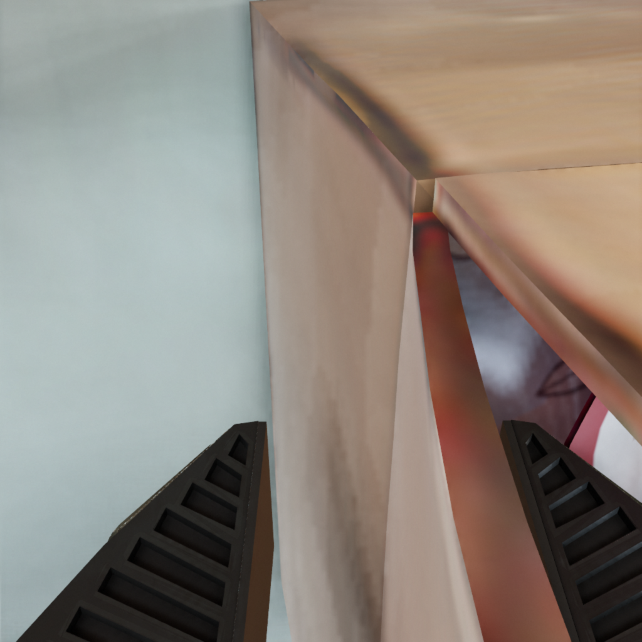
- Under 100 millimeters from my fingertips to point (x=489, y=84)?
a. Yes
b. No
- a.
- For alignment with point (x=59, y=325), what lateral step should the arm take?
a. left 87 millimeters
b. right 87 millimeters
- a.
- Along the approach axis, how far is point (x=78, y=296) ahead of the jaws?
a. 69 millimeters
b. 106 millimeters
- b.
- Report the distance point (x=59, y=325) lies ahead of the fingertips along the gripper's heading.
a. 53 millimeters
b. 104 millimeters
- b.
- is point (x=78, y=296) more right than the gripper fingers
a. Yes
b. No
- b.
